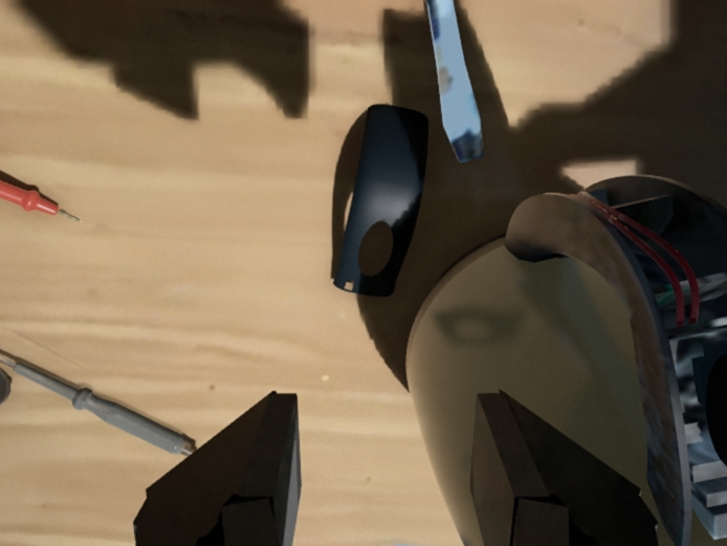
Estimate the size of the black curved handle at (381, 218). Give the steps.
True span ≈ 9.8 cm
Opposite edges: (366, 295), (403, 108)
Span in the image = √((403 - 366)² + (295 - 108)²) = 191 px
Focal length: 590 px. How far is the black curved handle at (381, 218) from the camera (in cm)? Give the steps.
Distance = focal length × true span / span in the image = 590 × 9.8 / 191 = 30.3 cm
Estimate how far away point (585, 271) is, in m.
0.25
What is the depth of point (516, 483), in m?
0.10
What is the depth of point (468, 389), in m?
0.23
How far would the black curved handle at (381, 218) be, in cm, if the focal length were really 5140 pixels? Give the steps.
Distance = focal length × true span / span in the image = 5140 × 9.8 / 191 = 263.7 cm
